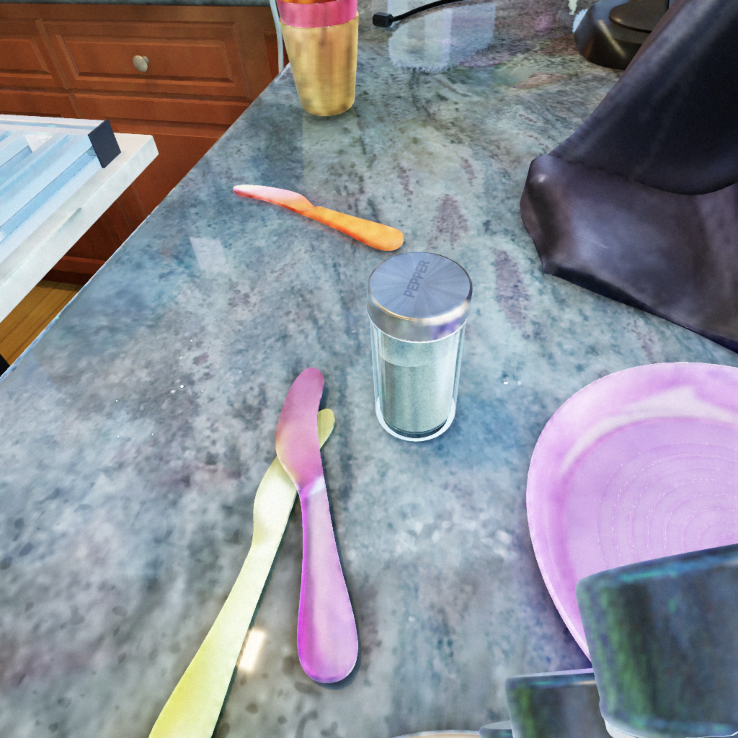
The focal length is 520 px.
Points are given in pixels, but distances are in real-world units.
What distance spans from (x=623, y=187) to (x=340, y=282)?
22.4 centimetres

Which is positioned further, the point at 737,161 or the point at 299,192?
the point at 299,192

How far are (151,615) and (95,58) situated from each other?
4.254 ft

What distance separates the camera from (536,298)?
1.137 feet

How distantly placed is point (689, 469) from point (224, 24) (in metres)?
1.140

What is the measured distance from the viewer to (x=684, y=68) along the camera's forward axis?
12.69 inches

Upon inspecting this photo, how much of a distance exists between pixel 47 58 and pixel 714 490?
1.469 metres

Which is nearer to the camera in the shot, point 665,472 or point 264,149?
point 665,472

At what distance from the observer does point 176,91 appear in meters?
1.141

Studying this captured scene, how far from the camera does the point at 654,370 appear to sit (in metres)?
0.272

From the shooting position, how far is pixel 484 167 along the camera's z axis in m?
0.465

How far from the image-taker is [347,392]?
0.301 m

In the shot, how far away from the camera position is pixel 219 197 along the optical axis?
0.452 meters

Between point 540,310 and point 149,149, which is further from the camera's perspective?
point 149,149

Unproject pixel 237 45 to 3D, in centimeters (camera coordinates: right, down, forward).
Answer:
(-26.3, -64.7, 104.2)

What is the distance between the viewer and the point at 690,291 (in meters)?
0.335

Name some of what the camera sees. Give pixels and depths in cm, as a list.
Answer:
- orange plastic knife (373,238): 38.9 cm
- purple plastic knife (299,449): 26.8 cm

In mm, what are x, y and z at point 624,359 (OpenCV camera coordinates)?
(151, -5, 307)
